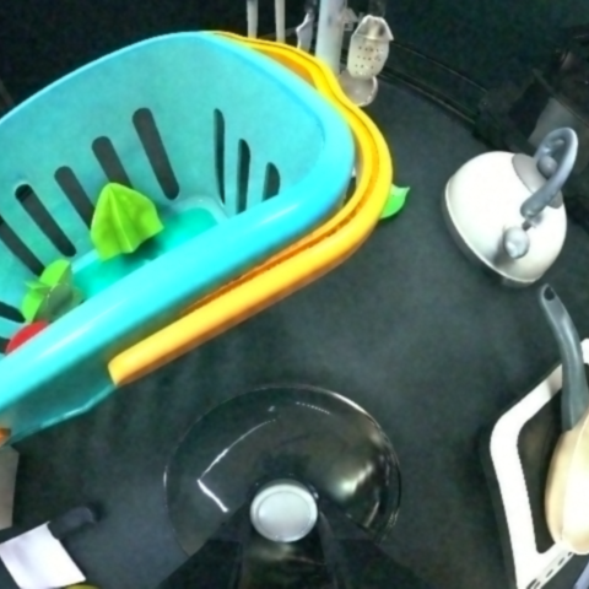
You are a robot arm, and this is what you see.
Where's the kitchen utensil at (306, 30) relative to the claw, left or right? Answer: Looks like right.
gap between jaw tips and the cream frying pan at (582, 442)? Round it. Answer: I estimate 22 centimetres.
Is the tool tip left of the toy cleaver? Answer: no
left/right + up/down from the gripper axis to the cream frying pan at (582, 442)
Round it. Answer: The in-plane displacement from the gripper axis to the cream frying pan at (582, 442) amounts to 22 centimetres to the right and 2 centimetres down.
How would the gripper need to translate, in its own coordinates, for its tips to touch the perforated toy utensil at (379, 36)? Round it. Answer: You'd move 7 centimetres to the right, 25 centimetres up and 10 centimetres forward.
